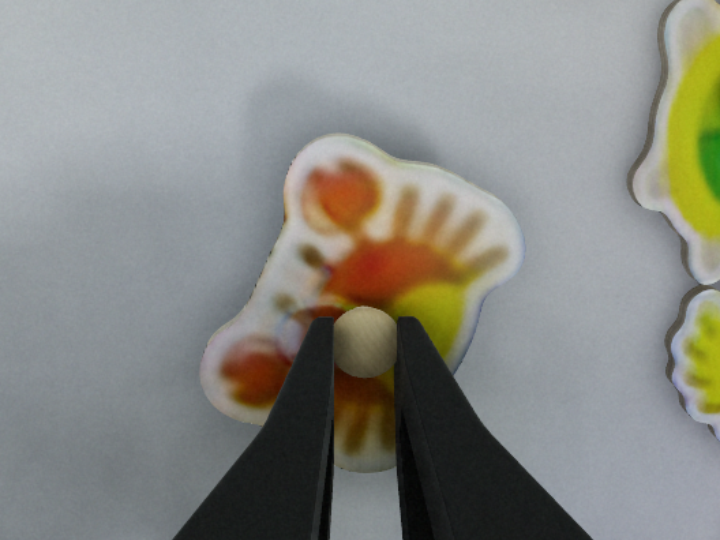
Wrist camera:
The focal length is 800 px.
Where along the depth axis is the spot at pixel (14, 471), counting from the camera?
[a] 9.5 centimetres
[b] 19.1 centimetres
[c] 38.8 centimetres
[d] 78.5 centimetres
b
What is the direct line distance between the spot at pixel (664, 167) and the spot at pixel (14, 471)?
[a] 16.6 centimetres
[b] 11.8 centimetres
a
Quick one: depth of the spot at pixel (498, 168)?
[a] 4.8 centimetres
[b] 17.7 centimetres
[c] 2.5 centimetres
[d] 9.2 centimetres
b
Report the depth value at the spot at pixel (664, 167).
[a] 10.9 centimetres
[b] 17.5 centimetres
b
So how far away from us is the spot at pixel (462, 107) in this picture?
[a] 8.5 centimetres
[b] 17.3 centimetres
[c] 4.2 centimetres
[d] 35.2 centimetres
b
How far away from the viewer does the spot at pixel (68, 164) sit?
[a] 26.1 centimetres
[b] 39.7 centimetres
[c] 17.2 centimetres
c
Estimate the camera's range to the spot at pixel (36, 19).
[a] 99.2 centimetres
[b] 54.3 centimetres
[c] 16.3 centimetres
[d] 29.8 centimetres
c
